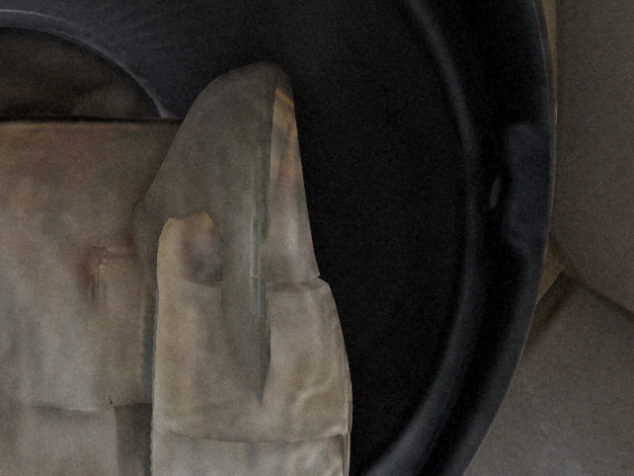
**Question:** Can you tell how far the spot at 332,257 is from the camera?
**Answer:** 0.165 m

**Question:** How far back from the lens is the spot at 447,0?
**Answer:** 0.079 m

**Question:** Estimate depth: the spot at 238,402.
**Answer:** 0.121 m

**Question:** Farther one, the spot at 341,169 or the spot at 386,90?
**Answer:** The spot at 341,169

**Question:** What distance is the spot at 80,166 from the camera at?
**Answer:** 0.138 m

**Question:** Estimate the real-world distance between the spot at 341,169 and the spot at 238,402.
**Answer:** 0.073 m

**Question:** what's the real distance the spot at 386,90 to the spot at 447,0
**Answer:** 0.030 m

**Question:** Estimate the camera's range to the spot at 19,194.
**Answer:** 0.134 m

